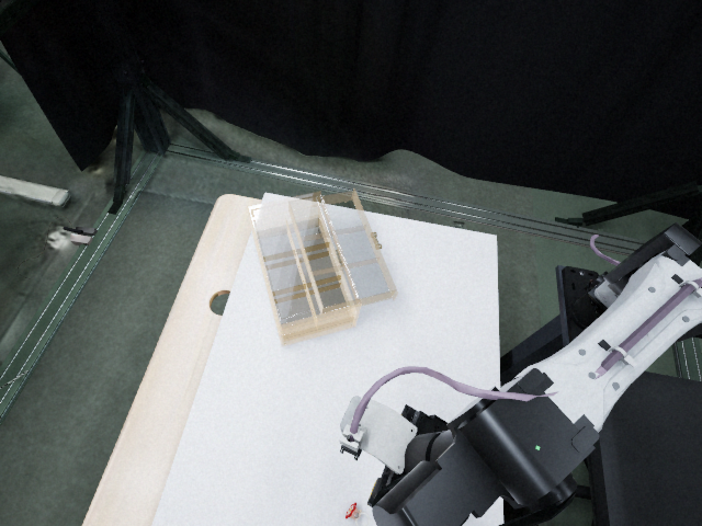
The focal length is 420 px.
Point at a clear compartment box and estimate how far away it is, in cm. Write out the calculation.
Position in the image: (337, 270)
Endpoints: (307, 194), (342, 330)
Apparent size = sqrt((342 - 307)^2 + (330 - 194)^2) = 140 px
Physical size ≈ 24.9 cm
Depth = focal length * physical size / apparent size = 420 * 24.9 / 140 = 74.7 cm
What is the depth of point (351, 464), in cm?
63.6
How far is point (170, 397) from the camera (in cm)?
67.9
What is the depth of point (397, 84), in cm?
149.8
